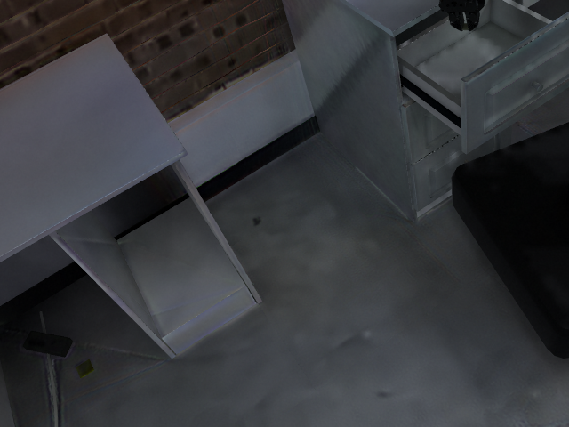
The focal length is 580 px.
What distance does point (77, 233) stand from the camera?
4.966 ft

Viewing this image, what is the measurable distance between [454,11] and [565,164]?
62.9 centimetres

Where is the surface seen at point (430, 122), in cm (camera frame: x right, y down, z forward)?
(40.6, -25.3, 159.3)

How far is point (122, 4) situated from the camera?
166.3cm

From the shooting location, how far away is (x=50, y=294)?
6.896ft

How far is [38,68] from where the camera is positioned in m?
1.657

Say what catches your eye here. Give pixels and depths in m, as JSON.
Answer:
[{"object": "open white drawer", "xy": [523, 54], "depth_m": 1.222}]

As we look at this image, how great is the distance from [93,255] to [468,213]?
1.041 m

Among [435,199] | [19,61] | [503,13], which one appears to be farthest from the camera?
[435,199]

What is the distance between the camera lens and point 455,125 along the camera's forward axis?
4.452 ft

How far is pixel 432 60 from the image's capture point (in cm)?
153.0

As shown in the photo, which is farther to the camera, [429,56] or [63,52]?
[63,52]

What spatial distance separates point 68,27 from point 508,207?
130.5 cm

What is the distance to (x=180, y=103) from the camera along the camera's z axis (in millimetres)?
1961

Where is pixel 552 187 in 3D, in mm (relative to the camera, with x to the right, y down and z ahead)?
(728, -71, 1545)

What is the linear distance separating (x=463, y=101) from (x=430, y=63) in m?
0.335

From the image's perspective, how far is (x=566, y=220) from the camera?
1473mm

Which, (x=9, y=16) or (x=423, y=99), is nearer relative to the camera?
(x=423, y=99)
